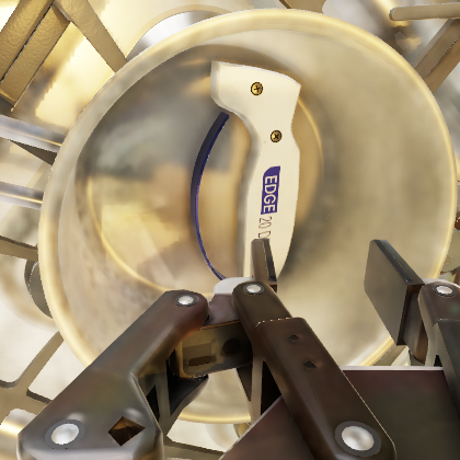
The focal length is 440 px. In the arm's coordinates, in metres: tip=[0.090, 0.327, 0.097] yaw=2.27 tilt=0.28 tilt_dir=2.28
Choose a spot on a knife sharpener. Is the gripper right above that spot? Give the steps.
Knife sharpener: pixel (240, 94)
Spot straight below the gripper: (236, 188)
Error right in the picture ≈ -0.003 m
Error up in the picture ≈ 0.054 m
Picture right, in the arm's axes = (cos(yaw), sin(yaw)) = (cos(2.27), sin(2.27)) = (-0.644, 0.765)
Picture up, in the arm's axes = (-sin(yaw), cos(yaw)) = (-0.765, -0.644)
Move = error right × picture right + error up × picture up = -0.003 × (-0.644, 0.765) + 0.054 × (-0.765, -0.644) = (-0.039, -0.037) m
Target = tip + move = (0.090, 0.327) + (-0.039, -0.037) = (0.051, 0.290) m
Distance to move = √((-0.039)² + (-0.037)²) = 0.054 m
Lined up (within 0.02 m)? 0.054 ≥ 0.02, so no
